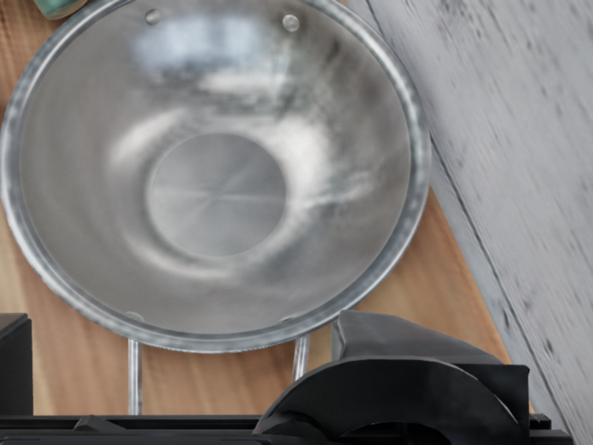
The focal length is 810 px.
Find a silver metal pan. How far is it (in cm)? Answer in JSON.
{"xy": [140, 135], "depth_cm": 21.6}
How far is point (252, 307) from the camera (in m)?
0.193
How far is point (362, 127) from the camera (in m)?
0.204
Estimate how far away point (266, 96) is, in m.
0.218
